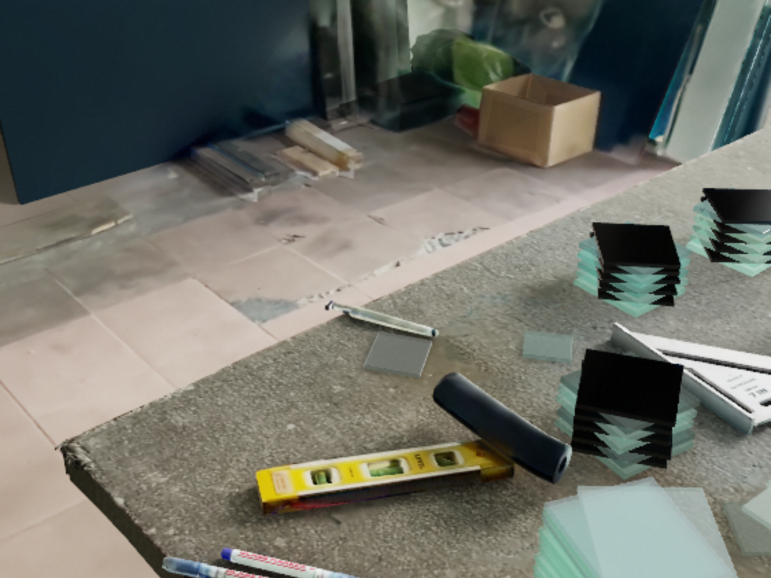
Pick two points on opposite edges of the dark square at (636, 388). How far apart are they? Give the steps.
Physical size ≈ 9.1 cm
Opposite edges: (580, 379), (680, 396)
Size in pixels = sqrt((680 - 580)^2 + (396 - 379)^2) = 101 px
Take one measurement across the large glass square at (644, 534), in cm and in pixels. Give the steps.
Physical size ≈ 9.5 cm
Opposite edges: (588, 534), (721, 535)
Size in pixels = sqrt((721 - 588)^2 + (535 - 534)^2) = 133 px
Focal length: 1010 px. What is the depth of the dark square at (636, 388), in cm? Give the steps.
Depth = focal length * physical size / size in pixels = 1010 * 9.1 / 101 = 91.0 cm
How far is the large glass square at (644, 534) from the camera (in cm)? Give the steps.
Depth = focal length * physical size / size in pixels = 1010 * 9.5 / 133 = 72.1 cm
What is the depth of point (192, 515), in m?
0.884
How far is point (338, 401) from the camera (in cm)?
102.3
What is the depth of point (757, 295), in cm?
120.4
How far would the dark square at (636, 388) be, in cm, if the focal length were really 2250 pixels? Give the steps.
Depth = focal length * physical size / size in pixels = 2250 * 9.1 / 101 = 202.7 cm
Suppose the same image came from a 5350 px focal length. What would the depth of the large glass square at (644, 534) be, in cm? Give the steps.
Depth = focal length * physical size / size in pixels = 5350 * 9.5 / 133 = 382.1 cm
